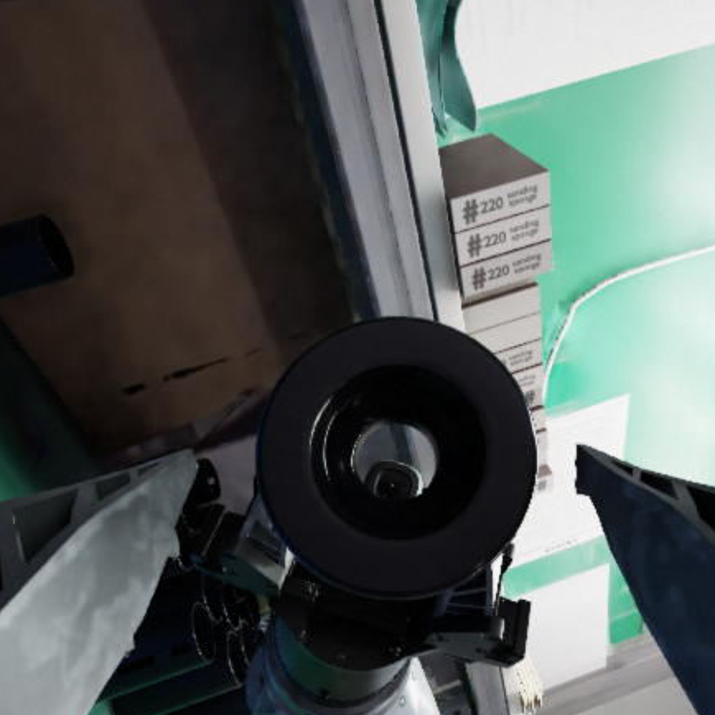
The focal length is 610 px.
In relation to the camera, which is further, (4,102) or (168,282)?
(168,282)

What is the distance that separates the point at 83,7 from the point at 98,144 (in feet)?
0.332

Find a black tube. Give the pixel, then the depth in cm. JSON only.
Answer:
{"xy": [20, 261], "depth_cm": 47.6}

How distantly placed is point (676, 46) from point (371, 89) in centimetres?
39.1

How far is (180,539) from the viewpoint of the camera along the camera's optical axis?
0.570 metres

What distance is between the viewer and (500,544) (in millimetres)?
102

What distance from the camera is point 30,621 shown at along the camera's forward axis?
0.069 meters

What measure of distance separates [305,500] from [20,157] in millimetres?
552

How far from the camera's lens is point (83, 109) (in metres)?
0.539

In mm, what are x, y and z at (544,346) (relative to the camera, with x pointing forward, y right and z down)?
(735, 232, -12)

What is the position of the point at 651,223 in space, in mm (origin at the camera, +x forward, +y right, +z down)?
(670, 333, -151)

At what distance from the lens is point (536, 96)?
572mm

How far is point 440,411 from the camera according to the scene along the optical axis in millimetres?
119

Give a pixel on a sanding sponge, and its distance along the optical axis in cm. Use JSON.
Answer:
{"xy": [486, 195], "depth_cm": 38.1}

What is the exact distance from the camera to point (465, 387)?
0.110 m

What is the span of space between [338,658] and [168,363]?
1.667 feet

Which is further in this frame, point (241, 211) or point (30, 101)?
point (241, 211)

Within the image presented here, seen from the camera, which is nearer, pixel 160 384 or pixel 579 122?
pixel 579 122

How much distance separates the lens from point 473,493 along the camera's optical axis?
105 millimetres
